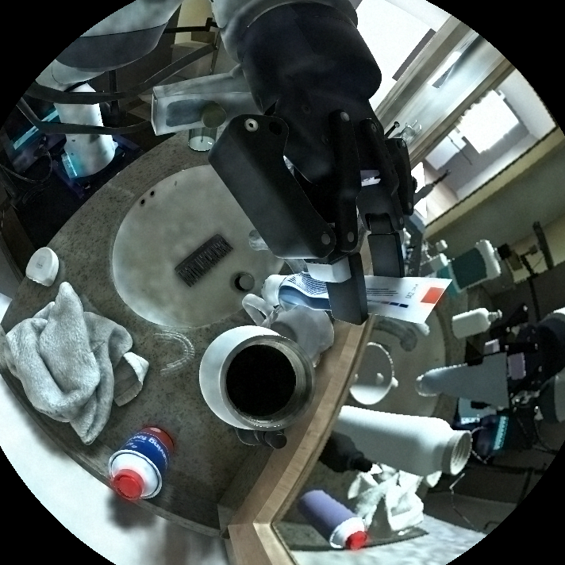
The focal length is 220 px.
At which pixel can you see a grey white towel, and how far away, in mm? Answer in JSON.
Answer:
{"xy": [78, 380], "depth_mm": 168}

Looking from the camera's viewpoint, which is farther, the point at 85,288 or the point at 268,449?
the point at 85,288

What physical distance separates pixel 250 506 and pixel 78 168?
81.4cm

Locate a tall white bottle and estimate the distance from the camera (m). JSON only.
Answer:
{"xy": [252, 383], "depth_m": 0.263}

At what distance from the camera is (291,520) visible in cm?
12.7

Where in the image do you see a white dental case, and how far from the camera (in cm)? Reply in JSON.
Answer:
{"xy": [44, 266], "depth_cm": 23.4}

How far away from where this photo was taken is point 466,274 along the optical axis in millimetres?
150

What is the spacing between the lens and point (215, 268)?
530 millimetres

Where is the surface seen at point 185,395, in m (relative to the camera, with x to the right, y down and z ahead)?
(-0.149, 0.173, 0.287)

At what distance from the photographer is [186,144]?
46.3 centimetres

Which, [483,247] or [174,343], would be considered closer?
[483,247]

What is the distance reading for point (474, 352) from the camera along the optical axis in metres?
0.106

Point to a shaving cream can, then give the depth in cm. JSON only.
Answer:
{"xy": [151, 459], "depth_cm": 15.3}

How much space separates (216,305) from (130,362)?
260mm

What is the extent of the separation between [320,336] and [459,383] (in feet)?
0.701

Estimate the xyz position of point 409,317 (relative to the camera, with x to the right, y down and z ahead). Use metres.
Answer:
(0.056, 0.015, 0.087)

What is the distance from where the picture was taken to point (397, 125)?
14.65 inches

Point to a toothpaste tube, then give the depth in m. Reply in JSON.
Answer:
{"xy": [401, 296], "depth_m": 0.108}

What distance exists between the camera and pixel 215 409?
0.116 meters

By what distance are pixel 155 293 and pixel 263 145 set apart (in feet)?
1.487

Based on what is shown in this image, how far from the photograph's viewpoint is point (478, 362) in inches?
3.93

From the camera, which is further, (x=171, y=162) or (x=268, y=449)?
(x=171, y=162)
